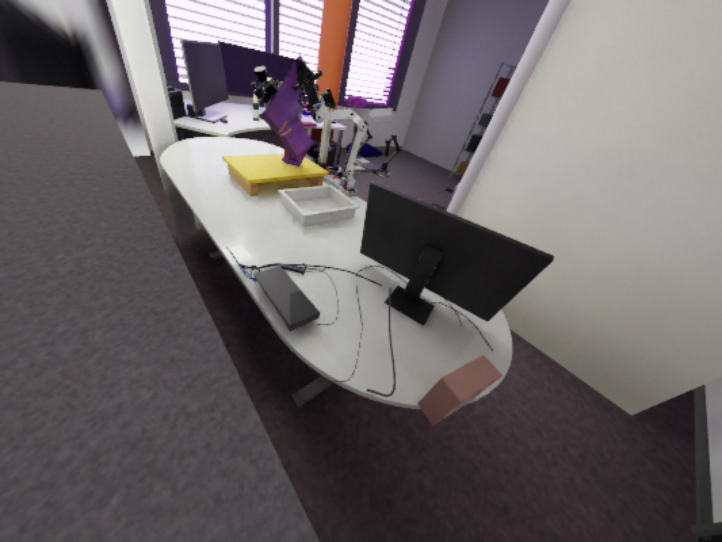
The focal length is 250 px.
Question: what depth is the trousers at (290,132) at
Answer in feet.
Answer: Maybe 4.6 feet.

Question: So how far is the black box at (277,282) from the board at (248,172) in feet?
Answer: 2.7 feet or so.

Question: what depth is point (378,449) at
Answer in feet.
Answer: Depth: 4.1 feet.

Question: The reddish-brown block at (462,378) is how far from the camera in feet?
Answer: Roughly 2.0 feet.

